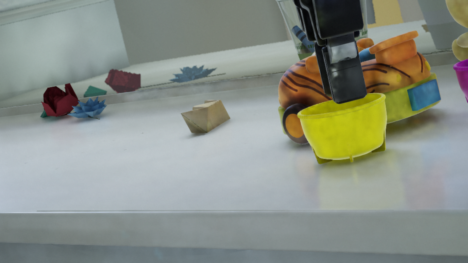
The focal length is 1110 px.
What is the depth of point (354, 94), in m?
0.700
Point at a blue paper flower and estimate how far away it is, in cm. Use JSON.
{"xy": [79, 112], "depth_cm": 132.1}
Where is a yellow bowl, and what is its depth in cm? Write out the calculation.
Pixel: (342, 122)
Endpoints: (305, 137), (386, 123)
Size in the image = sqrt((386 - 305)**2 + (137 - 123)**2) = 82 px
Physical size ~ 5.3 cm
Depth = focal length * physical size / size in the image = 1110 * 5.3 / 82 = 71.7 cm
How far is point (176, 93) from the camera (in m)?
1.344
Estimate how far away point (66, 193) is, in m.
0.844
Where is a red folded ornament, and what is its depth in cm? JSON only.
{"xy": [65, 102], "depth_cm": 139.9}
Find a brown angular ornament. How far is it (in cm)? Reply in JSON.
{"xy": [208, 119], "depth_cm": 98.9}
